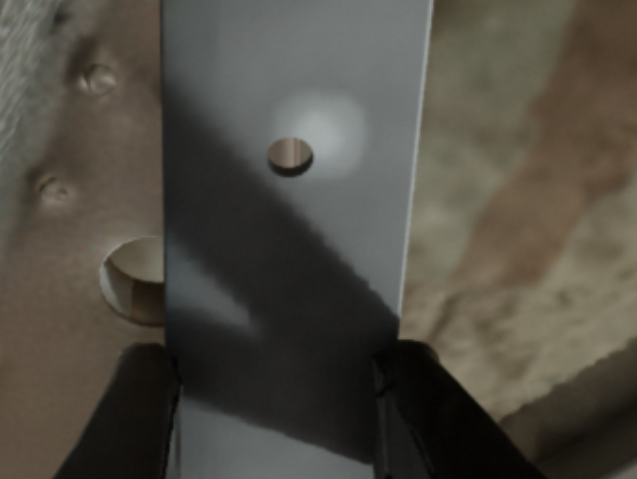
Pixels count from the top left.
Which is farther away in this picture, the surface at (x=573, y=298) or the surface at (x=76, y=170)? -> The more distant is the surface at (x=573, y=298).
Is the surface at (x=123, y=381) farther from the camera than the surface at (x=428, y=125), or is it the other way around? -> I'd go with the surface at (x=428, y=125).
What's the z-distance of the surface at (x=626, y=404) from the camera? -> The surface at (x=626, y=404) sits about 34.9 cm away.
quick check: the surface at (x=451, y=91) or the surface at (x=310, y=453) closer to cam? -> The nearer one is the surface at (x=310, y=453).
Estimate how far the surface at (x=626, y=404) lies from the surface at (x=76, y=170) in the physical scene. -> Around 18.3 cm.
